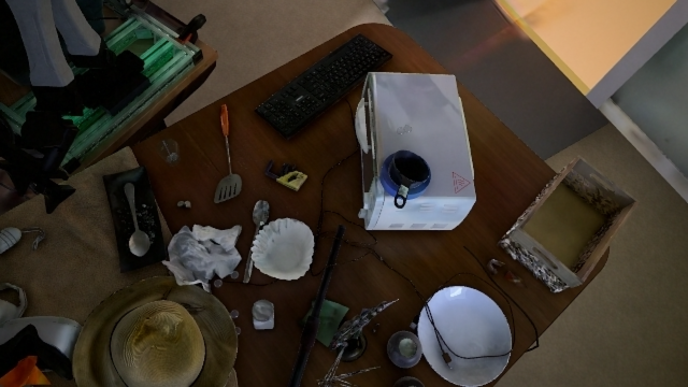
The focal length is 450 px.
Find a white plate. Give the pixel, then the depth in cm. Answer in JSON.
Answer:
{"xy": [474, 337], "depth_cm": 105.5}

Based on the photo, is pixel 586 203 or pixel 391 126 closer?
pixel 391 126

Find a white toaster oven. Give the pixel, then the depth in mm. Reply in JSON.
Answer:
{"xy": [450, 165], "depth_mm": 1018}

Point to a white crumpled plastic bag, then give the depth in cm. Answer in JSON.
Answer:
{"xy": [206, 256], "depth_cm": 104.9}

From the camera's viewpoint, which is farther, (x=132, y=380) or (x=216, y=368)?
(x=216, y=368)

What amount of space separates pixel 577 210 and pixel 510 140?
0.881 feet

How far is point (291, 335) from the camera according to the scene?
101.7 centimetres

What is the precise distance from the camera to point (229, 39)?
2.333 meters

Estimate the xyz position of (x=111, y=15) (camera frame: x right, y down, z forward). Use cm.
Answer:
(-72.5, -55.4, 140.0)

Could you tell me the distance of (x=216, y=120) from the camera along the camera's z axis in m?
1.237

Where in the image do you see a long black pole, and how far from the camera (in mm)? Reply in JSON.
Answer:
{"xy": [306, 341], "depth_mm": 970}

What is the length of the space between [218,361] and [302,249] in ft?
1.013

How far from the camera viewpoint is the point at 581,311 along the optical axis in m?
1.920

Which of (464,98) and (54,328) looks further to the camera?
(464,98)

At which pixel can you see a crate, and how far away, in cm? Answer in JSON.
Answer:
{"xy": [563, 226], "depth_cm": 120.9}

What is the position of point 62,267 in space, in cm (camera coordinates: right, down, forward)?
(-63.6, 16.7, 101.6)

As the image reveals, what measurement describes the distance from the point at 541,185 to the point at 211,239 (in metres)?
0.904

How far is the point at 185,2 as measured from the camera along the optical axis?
7.889ft

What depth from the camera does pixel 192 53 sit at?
1.325 m

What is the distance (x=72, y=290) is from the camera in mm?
998

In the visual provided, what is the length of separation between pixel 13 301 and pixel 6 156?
33.3 cm

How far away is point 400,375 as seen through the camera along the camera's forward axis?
100.6 cm

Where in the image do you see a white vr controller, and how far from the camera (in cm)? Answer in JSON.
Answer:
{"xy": [6, 241], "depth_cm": 100.2}
